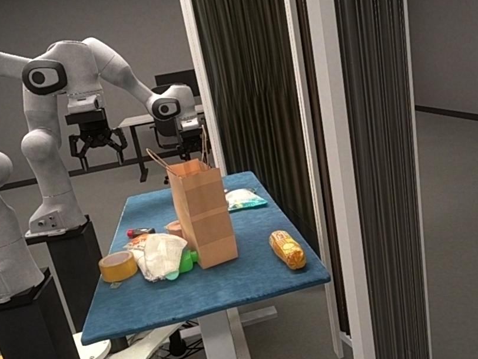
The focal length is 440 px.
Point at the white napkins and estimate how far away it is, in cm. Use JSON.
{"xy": [159, 262], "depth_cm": 119.8}
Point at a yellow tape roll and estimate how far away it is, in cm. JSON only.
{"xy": [119, 260], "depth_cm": 132.0}
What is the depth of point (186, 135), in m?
1.779
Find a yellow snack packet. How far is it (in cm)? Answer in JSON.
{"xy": [281, 239], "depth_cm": 121.5}
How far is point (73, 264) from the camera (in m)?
1.731
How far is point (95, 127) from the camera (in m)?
1.174
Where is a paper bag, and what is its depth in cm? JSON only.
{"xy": [193, 189], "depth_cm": 118.7}
